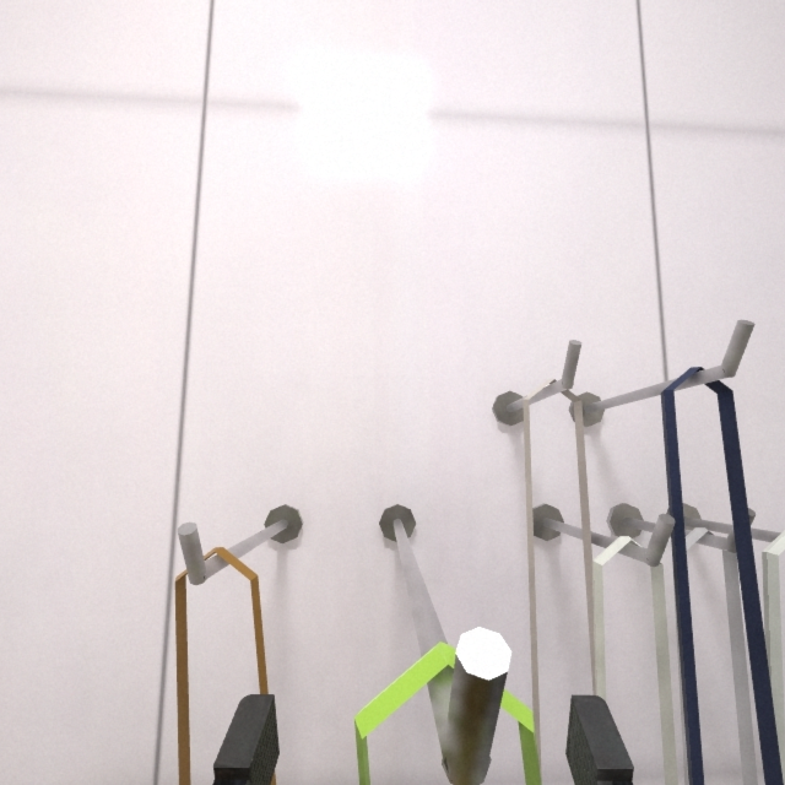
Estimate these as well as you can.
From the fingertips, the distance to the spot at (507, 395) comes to 13.6 inches.
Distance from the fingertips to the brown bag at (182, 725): 7.1 inches.
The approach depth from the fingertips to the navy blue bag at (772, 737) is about 4.5 inches.
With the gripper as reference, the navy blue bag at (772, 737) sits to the right.
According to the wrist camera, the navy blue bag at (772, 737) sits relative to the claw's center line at 5.3 inches down.
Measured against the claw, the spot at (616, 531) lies right.
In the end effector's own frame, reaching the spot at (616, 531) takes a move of 6.9 inches right, 4.7 inches down and 11.6 inches forward.
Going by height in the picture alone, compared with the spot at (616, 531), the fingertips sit lower.
